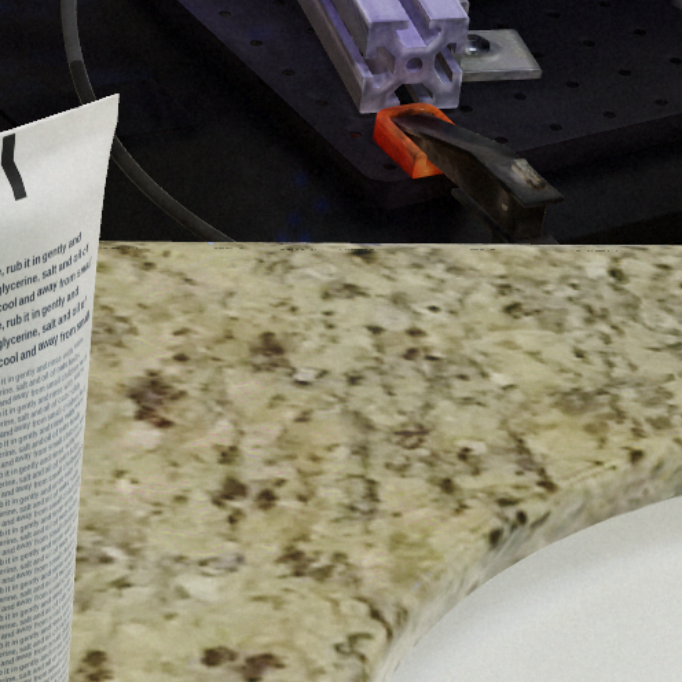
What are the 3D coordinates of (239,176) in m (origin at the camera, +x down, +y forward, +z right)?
(-0.062, 1.305, -0.038)

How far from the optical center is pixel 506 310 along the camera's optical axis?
3.395ft

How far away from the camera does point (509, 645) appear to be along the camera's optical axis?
0.99 meters

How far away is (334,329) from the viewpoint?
1.02m

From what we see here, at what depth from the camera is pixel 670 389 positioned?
3.307ft

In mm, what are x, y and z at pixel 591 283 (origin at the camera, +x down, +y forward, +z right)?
(-17, 1052, 77)

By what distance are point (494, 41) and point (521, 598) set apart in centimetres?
43.0

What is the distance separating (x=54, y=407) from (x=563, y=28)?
2.244ft

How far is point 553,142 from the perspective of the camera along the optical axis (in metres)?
1.32

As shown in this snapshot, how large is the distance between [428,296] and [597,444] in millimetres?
85

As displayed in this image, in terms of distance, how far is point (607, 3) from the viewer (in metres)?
1.42

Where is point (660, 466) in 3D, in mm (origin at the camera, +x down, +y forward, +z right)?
(36, 983, 91)

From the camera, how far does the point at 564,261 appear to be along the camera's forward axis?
41.75 inches

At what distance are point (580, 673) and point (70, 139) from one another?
332mm

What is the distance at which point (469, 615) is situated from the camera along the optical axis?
0.97m

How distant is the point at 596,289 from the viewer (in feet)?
3.44
